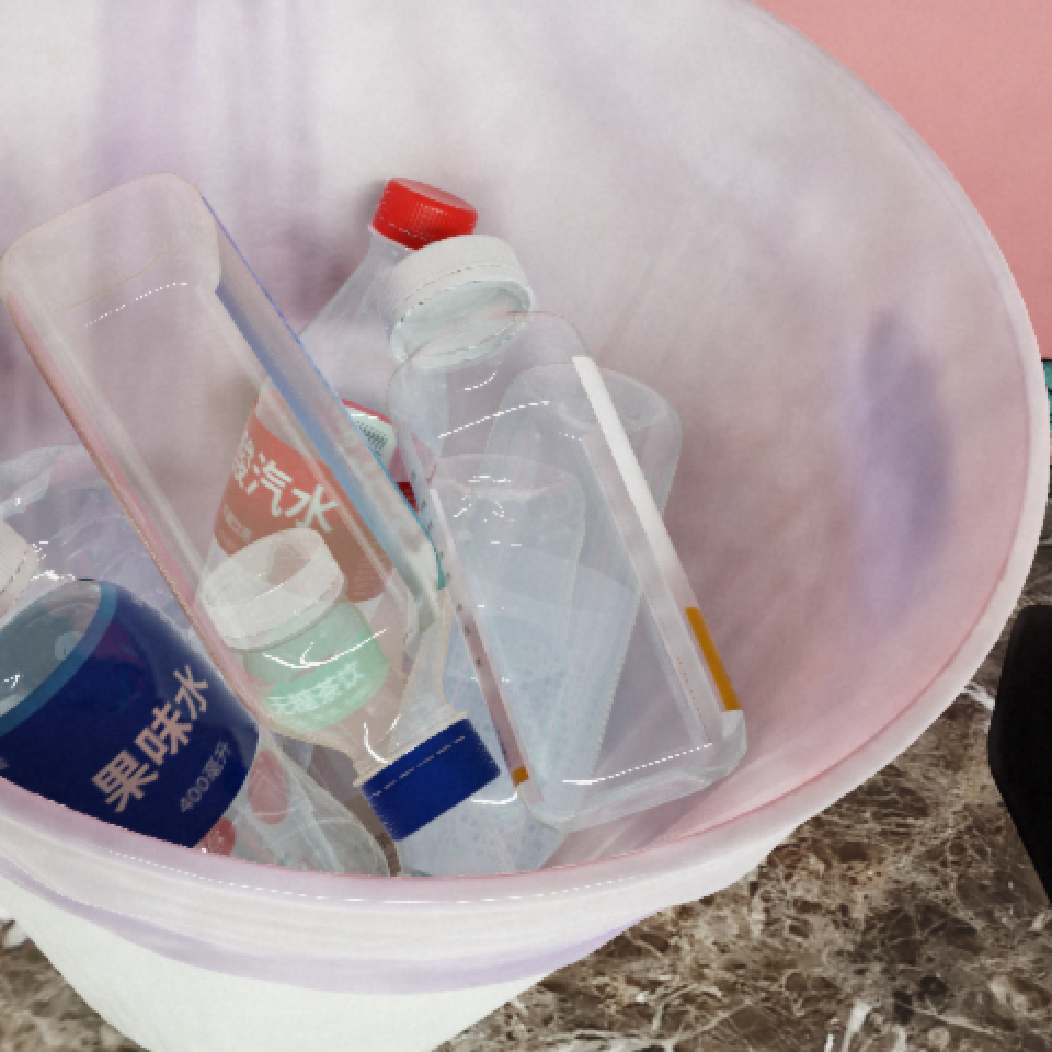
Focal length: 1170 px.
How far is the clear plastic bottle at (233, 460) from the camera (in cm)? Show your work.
Physical size: about 15.8 cm
Edge pixels: (72, 206), (416, 746)
Apparent size = sqrt((416 - 72)^2 + (746 - 206)^2) = 640 px
Distance from the camera = focal length * physical size / apparent size = 1170 * 15.8 / 640 = 28.9 cm
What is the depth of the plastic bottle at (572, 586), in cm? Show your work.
Physical size: about 13.8 cm
Edge pixels: (468, 282), (648, 808)
Apparent size = sqrt((648 - 468)^2 + (808 - 282)^2) = 556 px
Distance from the camera = focal length * physical size / apparent size = 1170 * 13.8 / 556 = 29.0 cm
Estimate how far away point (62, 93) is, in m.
0.30
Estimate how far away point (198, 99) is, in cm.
32.6
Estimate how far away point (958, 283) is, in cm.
25.0
